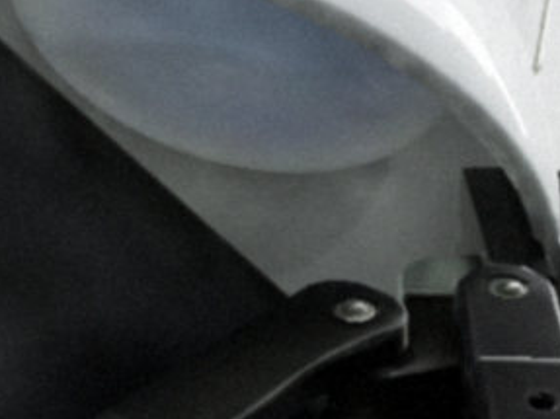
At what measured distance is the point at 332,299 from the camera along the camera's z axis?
0.123 m

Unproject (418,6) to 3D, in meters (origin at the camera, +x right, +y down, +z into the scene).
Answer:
(0.016, -0.023, 0.122)

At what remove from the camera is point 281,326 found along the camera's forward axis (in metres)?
0.117

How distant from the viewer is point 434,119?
18.9 cm

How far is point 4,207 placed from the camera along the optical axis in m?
0.117

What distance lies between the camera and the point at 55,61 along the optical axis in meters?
0.201

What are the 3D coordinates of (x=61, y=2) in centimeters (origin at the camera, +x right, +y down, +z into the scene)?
(-3.8, -3.6, 18.7)

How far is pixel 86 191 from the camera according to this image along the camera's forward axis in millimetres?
127

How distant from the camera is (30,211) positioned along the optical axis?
0.120 meters

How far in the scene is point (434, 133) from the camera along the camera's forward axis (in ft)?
0.626

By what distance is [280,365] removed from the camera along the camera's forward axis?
0.110 m

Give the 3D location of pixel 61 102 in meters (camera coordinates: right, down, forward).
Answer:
(-0.026, -0.013, 0.126)
